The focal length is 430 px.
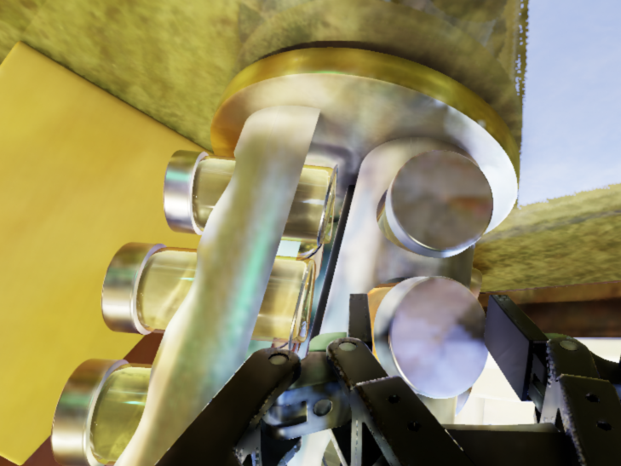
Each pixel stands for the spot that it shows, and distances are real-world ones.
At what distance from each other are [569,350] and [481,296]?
371mm

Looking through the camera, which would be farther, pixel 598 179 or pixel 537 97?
pixel 598 179

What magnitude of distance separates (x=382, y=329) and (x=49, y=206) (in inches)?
8.27

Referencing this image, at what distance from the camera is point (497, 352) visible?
145mm

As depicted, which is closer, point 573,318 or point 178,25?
point 178,25

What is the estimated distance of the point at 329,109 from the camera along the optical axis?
0.701 ft

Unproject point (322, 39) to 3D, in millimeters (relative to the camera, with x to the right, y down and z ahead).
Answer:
(7, -93, 209)

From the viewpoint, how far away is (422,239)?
17.0 cm

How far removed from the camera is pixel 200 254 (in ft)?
0.663

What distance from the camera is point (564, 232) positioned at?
304mm

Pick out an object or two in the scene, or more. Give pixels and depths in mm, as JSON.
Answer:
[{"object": "jar", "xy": [106, 430], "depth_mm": 175}]

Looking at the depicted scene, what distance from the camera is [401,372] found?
14.9 centimetres

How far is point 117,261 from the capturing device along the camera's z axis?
0.200 m

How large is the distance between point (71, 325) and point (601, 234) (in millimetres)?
353

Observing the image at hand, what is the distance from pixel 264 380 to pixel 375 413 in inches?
1.20

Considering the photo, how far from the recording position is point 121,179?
0.946 ft

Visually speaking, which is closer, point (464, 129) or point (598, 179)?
point (464, 129)

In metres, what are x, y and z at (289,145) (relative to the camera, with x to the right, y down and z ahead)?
(-0.009, -0.042, 0.208)
